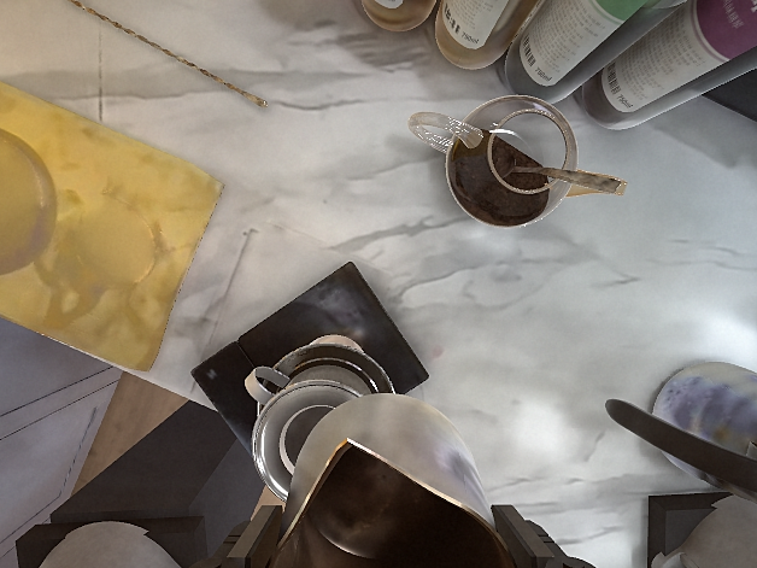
Query: Which way, and how far, should the hand shift sideways to be centered on the steel gooseneck kettle at pixel (703, 414)? Give it in m.
Result: 0.28 m to the right
Query: Which way, and how far, should the hand shift sideways to be centered on the long bar spoon at pixel (254, 100)? Give it in m.
Result: 0.11 m to the left
Query: tcp to the steel gooseneck kettle at pixel (703, 414) along the approach axis, how far
Give it in m.
Result: 0.20 m
